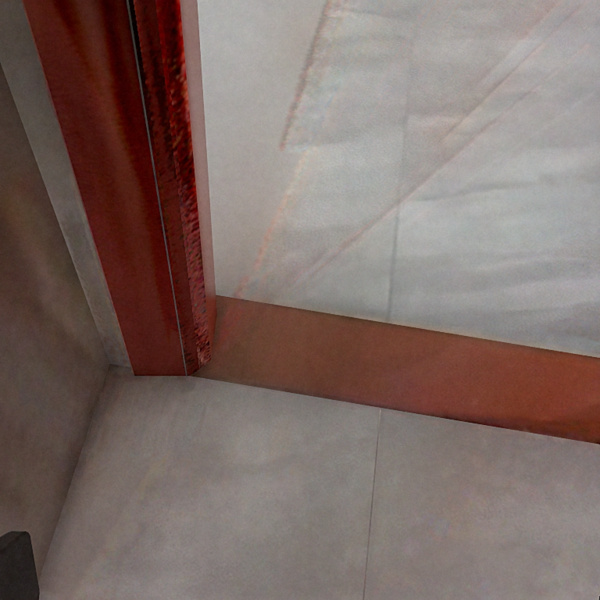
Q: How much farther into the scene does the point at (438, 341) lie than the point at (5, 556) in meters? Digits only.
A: 1.008
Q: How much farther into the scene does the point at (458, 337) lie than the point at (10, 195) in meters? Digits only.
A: 0.471
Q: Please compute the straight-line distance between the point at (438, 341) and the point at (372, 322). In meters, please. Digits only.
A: 0.109
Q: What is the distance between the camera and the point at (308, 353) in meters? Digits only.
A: 1.081
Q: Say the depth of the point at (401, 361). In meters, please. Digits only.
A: 1.085
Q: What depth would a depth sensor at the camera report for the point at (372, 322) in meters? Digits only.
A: 1.120
